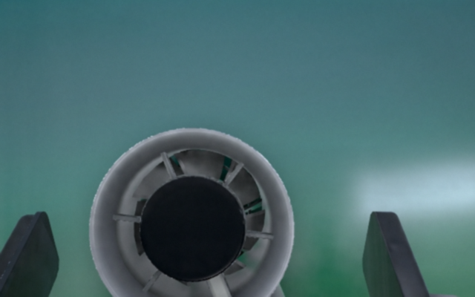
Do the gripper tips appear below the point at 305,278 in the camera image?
no
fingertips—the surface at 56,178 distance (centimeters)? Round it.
9 cm
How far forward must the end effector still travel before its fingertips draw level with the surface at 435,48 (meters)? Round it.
0.08 m
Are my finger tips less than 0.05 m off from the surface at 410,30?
no
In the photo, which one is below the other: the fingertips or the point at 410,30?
the fingertips
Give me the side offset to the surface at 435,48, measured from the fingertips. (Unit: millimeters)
right: 89 mm
